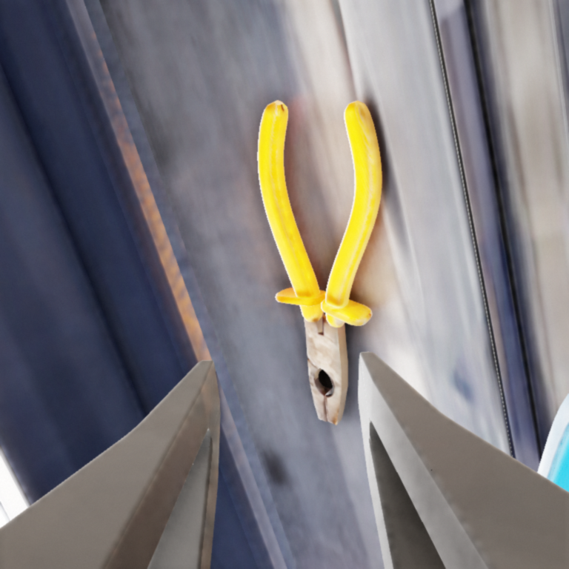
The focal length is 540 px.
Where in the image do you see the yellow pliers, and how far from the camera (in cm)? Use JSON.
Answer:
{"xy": [272, 124], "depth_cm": 20.7}

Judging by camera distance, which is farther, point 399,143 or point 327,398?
point 327,398

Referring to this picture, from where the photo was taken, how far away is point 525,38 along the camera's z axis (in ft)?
0.587

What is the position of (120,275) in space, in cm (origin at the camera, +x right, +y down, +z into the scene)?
(-4.6, -0.3, 15.2)

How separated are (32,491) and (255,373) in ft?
0.531

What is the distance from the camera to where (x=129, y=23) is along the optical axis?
0.232 m

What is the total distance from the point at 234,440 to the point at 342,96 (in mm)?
132

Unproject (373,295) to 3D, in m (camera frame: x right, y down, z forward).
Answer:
(0.038, 0.005, 0.232)

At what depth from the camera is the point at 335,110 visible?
20.6 cm

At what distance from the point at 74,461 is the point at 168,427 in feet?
0.232

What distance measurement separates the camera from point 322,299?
0.235 metres

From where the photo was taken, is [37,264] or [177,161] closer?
[37,264]

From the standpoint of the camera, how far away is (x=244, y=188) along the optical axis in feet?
0.798

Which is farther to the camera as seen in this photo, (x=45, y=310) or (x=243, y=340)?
(x=243, y=340)

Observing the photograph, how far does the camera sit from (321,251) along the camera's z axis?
0.780 ft

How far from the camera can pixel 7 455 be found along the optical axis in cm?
12.1

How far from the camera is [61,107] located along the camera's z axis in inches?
5.48

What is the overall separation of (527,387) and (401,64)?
14.1 centimetres
